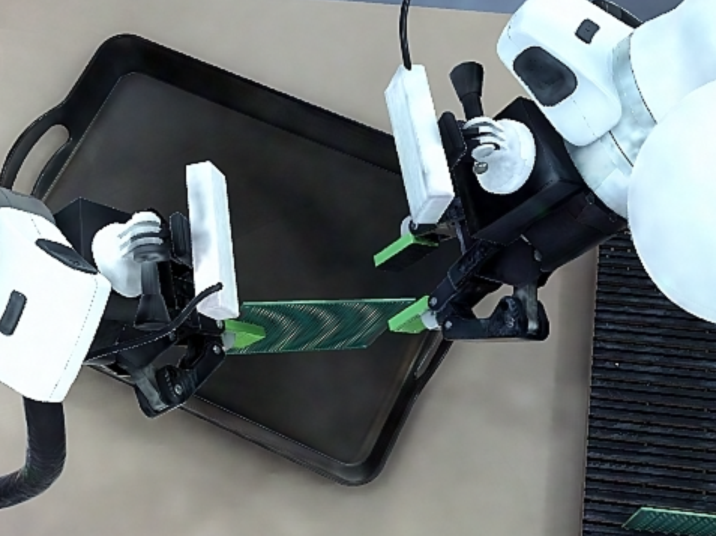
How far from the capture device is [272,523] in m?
0.821

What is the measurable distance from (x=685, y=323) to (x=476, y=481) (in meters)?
0.203

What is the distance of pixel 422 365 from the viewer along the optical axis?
0.861m

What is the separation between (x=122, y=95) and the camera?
0.975 meters

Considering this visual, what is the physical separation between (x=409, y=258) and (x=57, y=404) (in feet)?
0.770

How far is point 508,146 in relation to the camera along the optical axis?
0.526 m

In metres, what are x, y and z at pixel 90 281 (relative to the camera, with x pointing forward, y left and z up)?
(0.495, 0.122, -0.006)

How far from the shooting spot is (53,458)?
1.869ft

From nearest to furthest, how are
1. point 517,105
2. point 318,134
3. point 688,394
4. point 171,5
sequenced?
point 517,105, point 688,394, point 318,134, point 171,5

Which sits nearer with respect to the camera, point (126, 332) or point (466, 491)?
point (126, 332)

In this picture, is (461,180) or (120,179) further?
(120,179)

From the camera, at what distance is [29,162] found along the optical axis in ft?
3.145

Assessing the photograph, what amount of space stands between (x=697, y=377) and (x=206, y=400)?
1.254ft

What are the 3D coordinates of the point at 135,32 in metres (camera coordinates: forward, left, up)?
(1.005, 0.204, 0.217)

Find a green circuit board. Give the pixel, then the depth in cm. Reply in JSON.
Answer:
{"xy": [694, 524], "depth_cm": 73.3}

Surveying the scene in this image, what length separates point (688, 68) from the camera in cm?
48.2

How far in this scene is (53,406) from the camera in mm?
552

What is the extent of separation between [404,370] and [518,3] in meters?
1.359
